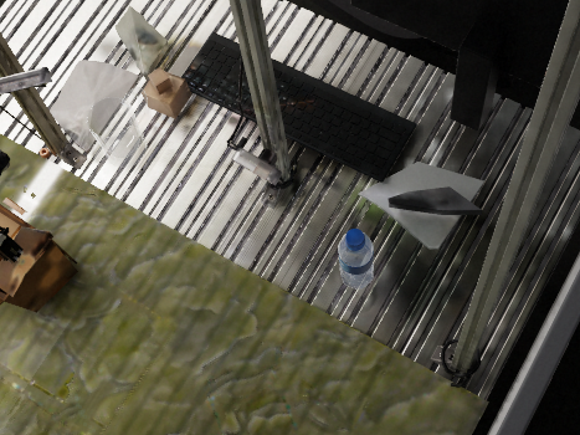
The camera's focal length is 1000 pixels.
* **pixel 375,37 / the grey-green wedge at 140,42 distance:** 2.0 ft.
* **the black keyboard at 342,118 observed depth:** 6.1 ft.
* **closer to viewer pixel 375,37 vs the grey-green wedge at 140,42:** The grey-green wedge at 140,42.
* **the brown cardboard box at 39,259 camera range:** 5.5 ft.
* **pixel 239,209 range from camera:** 6.1 ft.
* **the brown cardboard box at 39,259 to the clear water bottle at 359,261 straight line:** 1.8 ft.
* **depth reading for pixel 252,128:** 6.2 ft.
